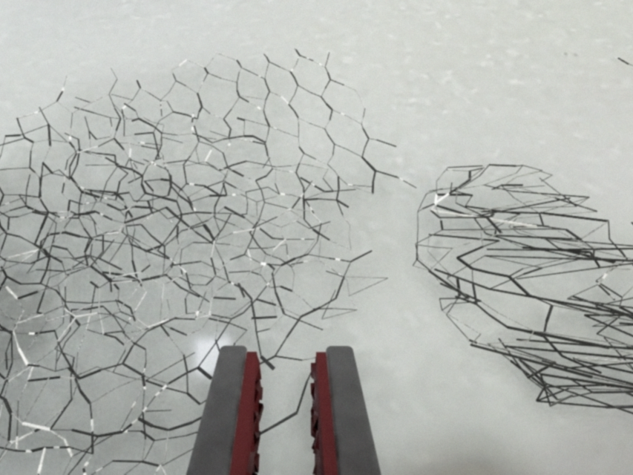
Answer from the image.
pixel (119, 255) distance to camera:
16.2 cm
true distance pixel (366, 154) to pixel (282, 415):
11.2 cm
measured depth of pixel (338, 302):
15.5 cm
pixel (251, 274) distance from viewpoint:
16.0 cm
